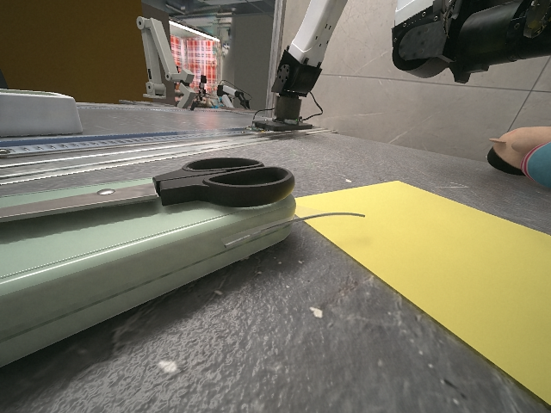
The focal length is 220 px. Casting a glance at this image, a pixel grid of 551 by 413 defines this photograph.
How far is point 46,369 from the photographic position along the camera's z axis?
0.07m

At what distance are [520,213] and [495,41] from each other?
189mm

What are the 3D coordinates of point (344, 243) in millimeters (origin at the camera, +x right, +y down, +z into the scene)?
(46, 25, 145)

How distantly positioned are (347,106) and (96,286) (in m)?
0.85

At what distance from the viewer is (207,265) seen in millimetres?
101

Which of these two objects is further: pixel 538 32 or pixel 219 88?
pixel 219 88

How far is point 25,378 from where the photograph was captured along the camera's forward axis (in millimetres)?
65

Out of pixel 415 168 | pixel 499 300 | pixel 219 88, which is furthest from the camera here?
pixel 219 88

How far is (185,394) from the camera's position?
0.216ft

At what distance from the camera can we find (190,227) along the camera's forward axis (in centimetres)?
9.3

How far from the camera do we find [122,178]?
7.94 inches

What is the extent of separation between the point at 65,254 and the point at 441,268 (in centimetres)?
18.3

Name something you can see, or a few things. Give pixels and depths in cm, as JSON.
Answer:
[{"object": "black scissors", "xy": [248, 183], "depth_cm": 13.5}]

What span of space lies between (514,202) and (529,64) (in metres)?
0.52

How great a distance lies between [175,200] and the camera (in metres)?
0.10

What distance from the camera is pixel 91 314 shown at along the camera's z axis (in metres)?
0.07

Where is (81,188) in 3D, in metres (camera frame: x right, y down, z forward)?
(-0.100, -0.010, 0.113)

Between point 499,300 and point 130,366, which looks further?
point 499,300
